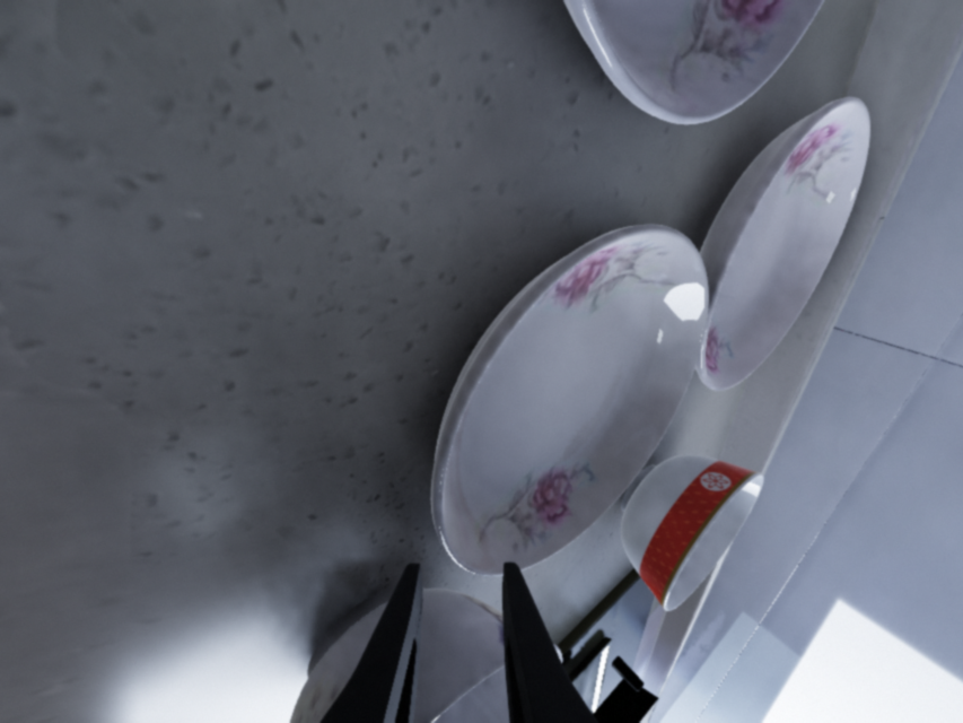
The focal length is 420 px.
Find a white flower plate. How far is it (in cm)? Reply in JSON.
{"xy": [497, 478], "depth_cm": 18.0}
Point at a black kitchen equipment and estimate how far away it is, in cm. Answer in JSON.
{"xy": [636, 704], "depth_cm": 37.3}
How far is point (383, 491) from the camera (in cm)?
15.2
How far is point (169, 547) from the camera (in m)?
0.112
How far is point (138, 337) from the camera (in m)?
0.088
